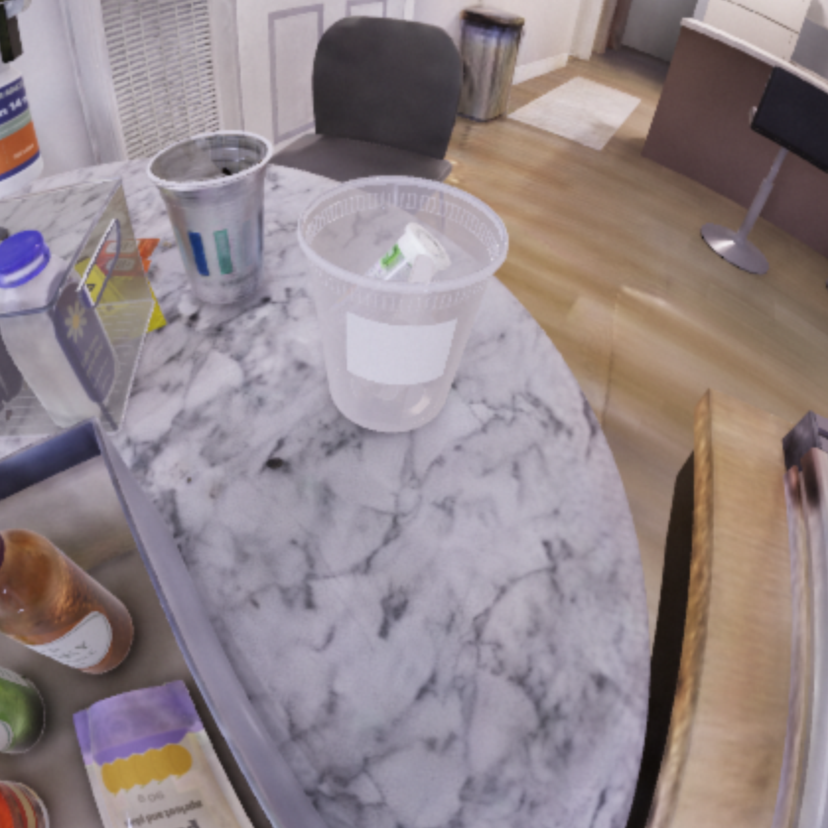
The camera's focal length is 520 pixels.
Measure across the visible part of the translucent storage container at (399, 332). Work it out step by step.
Physical size: about 15.9 cm
Opposite edges: (333, 401), (426, 179)
Size in the image = sqrt((426 - 333)^2 + (401 - 179)^2) = 241 px
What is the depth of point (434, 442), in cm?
35.2
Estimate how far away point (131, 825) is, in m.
0.17
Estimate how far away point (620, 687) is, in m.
0.26
